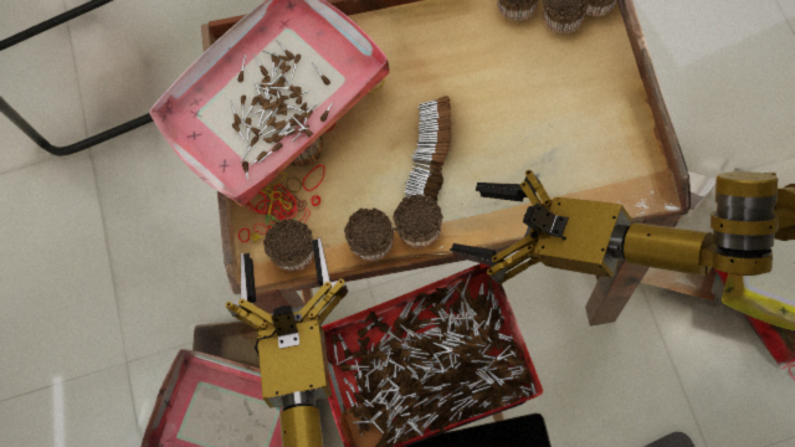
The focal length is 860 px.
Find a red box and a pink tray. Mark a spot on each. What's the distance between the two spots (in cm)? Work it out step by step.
Red box: pixel (344, 329), depth ≈ 148.9 cm
Pink tray: pixel (199, 106), depth ≈ 137.1 cm
Gap in the image plane ≈ 43.2 cm
Depth gap = 148.9 - 137.1 = 11.8 cm
Total distance = √(gap in the image plane² + depth gap²) = √(43.2² + 11.8²) = 44.8 cm
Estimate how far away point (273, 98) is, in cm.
136.4
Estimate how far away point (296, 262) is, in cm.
127.1
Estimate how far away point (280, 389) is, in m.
1.085
